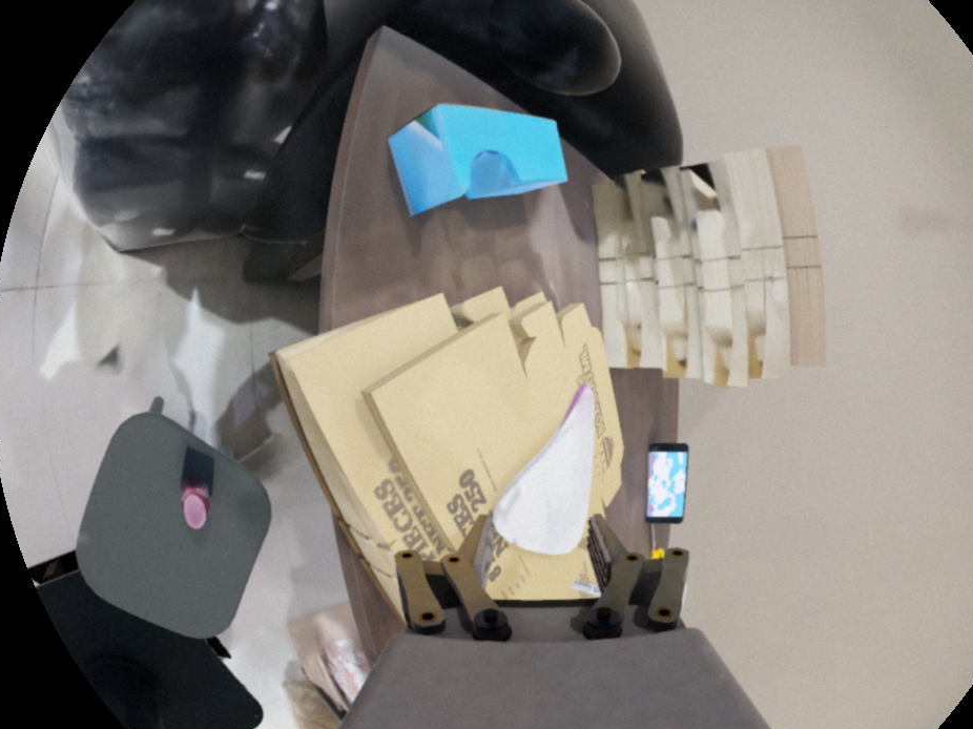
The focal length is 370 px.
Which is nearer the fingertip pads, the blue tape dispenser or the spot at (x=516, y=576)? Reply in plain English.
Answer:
For the blue tape dispenser versus the spot at (x=516, y=576), the item nearer the tool tip is the spot at (x=516, y=576).
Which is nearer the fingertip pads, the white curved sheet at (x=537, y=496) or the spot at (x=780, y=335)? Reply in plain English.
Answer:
For the white curved sheet at (x=537, y=496) versus the spot at (x=780, y=335), the item nearer the tool tip is the white curved sheet at (x=537, y=496).
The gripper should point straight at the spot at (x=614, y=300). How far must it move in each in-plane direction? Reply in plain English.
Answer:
The end effector points straight at the spot at (x=614, y=300) after shifting 0.105 metres to the right and 0.181 metres up.
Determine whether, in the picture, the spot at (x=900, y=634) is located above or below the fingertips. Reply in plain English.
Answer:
In the picture, the spot at (x=900, y=634) is below the fingertips.
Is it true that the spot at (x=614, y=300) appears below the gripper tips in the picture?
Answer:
No.
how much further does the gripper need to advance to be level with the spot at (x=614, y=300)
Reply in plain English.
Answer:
Along the gripper's pointing direction, the spot at (x=614, y=300) lies ahead of the fingertips by 0.288 metres.
